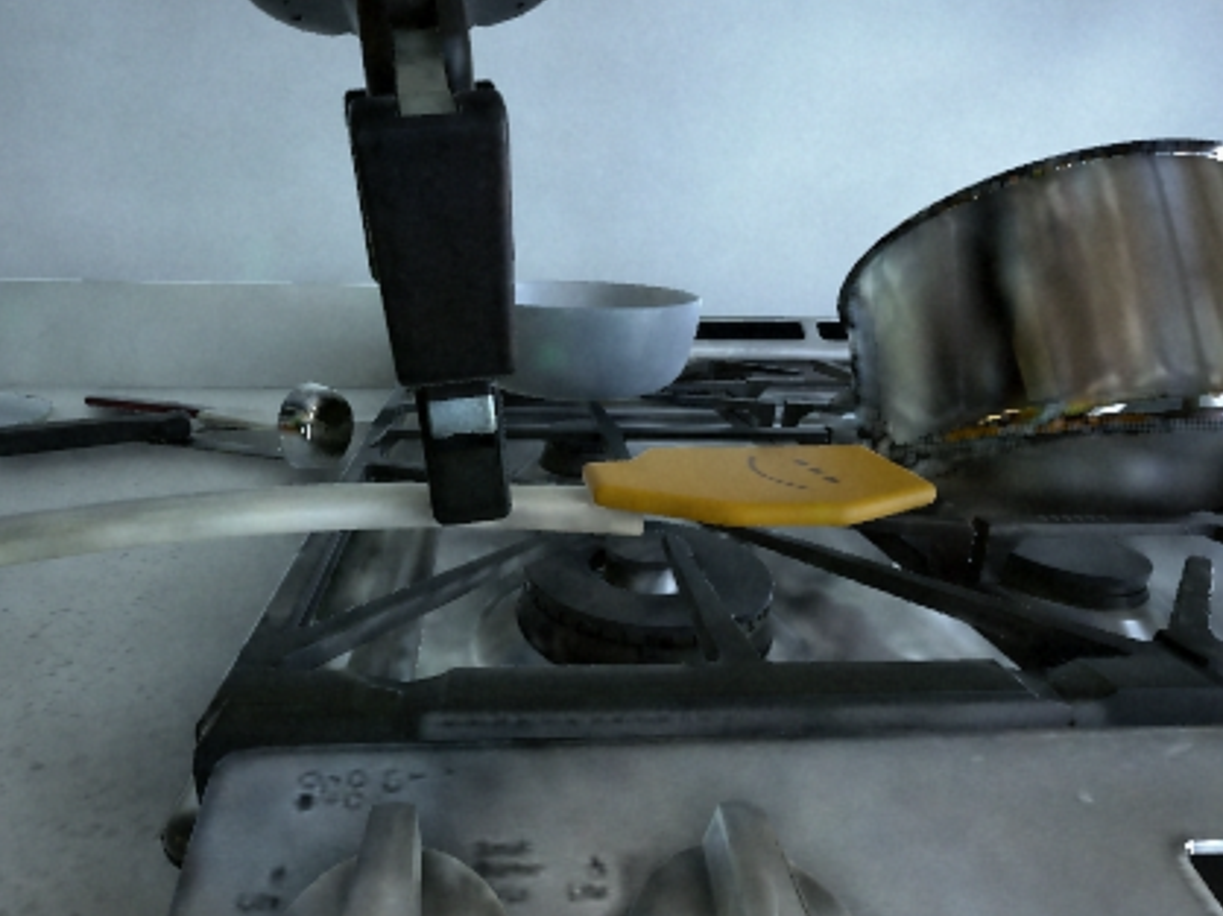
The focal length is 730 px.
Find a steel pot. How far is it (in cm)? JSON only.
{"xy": [1045, 279], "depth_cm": 25.0}
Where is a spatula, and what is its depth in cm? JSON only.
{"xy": [355, 513], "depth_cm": 20.4}
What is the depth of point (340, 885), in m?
0.145
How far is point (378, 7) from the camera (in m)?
0.139
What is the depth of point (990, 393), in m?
0.253
